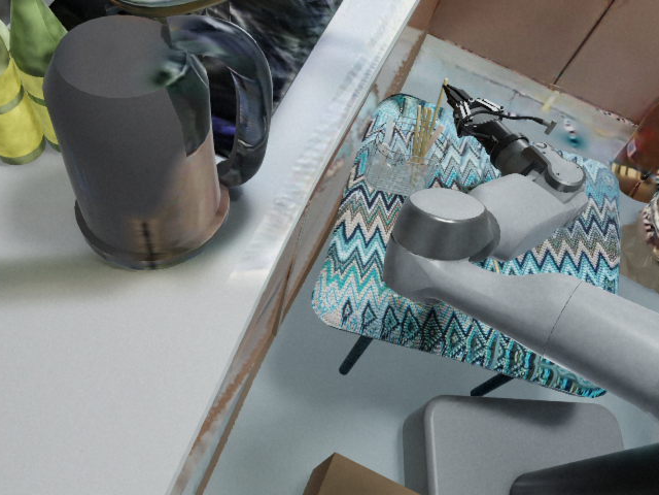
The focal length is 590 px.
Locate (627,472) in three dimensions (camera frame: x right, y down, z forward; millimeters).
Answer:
(458, 346, 930)

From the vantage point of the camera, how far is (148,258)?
2.454 ft

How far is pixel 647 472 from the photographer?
0.886 m

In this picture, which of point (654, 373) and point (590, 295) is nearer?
point (654, 373)

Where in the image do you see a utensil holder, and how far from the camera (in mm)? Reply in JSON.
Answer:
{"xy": [412, 182], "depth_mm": 1261}

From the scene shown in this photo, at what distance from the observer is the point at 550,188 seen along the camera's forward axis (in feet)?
2.958

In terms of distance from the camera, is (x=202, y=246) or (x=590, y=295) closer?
(x=590, y=295)

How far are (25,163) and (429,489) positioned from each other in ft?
3.356

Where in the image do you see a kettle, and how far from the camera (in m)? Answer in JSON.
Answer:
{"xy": [113, 110], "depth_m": 0.553}

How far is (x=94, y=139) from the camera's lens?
571mm

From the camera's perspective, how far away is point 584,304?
0.572m

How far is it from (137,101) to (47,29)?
0.211m

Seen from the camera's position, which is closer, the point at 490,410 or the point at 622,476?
the point at 622,476

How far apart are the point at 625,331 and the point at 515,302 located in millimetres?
99

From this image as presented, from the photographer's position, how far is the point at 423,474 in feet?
4.339

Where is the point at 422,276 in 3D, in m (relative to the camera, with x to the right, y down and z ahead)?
(0.101, 0.032, 0.645)

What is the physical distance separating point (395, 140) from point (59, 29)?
2.438 ft

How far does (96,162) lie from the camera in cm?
60.1

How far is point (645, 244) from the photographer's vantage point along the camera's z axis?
1.754m
